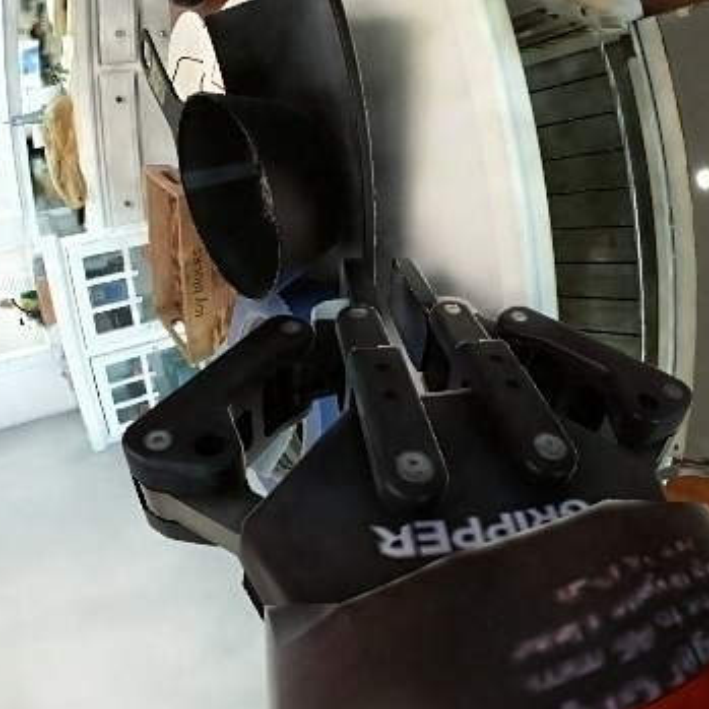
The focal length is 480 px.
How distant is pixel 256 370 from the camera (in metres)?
0.104

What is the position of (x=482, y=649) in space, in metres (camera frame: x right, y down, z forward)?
(0.012, 0.027, 0.037)

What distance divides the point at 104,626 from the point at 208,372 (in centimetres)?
191.2

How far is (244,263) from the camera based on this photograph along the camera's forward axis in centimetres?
21.0

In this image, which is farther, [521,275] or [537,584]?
[521,275]

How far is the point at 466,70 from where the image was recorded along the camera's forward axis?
0.429ft

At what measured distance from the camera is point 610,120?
0.247 metres

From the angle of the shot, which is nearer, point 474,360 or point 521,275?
point 474,360

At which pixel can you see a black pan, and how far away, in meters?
[287, 157], 0.153 meters

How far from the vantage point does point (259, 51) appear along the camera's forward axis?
178 millimetres

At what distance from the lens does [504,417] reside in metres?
0.089

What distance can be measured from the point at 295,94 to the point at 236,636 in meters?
1.810

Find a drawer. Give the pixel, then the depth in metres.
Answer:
[112, 135], 1.580 metres

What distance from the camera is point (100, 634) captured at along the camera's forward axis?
1410 mm

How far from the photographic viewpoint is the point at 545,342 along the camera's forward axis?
0.396ft

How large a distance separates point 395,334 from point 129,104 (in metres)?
1.898

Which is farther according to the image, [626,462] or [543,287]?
[543,287]

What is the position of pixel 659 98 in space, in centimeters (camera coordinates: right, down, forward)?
(18.3, -13.6, 21.2)

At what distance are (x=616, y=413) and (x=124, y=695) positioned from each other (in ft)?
5.972
